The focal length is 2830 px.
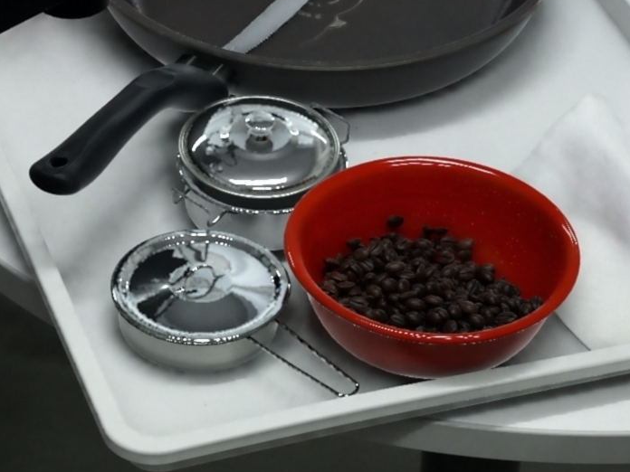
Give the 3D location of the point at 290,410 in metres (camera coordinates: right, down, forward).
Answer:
(-0.013, 0.091, 1.484)

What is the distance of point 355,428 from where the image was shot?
1.514 m

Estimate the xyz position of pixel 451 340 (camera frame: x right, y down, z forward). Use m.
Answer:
(0.072, 0.055, 1.491)

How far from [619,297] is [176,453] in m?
0.285

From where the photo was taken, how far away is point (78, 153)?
1555mm

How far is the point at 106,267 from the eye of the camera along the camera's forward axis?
1613 mm

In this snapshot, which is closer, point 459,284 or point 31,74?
point 459,284

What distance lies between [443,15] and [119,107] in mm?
304

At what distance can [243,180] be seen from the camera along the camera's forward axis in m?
1.620

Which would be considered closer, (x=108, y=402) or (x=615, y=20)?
(x=108, y=402)

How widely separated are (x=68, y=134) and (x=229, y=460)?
90.1 centimetres

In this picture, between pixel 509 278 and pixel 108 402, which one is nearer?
pixel 108 402

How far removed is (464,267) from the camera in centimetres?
160.9

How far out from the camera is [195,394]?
1.530m

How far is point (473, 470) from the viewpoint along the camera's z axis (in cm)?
211.0

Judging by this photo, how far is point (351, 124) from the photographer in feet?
5.682

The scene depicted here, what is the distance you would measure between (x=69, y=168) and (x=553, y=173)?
11.27 inches
